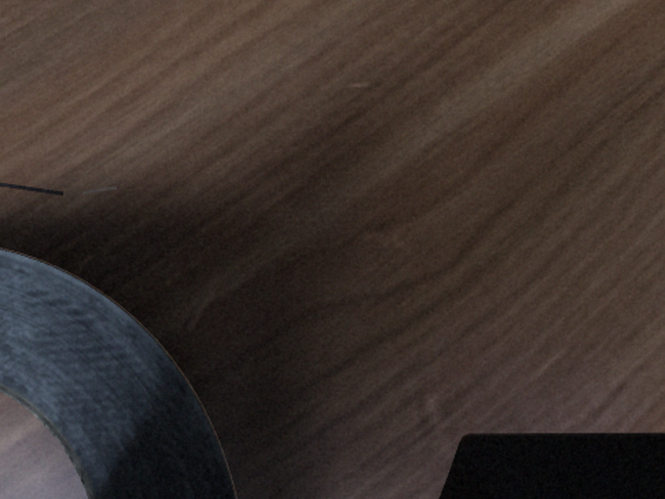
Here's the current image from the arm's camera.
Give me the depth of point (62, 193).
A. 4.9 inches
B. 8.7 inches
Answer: B
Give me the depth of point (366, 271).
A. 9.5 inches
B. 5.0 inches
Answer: A
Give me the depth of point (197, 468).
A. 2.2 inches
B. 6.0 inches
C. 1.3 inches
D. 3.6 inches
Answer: B
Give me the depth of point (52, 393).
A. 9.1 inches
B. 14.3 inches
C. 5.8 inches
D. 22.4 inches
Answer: C
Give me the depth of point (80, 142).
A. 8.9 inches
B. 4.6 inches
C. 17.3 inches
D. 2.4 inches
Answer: A
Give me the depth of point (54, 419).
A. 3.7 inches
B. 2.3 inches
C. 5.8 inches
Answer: C
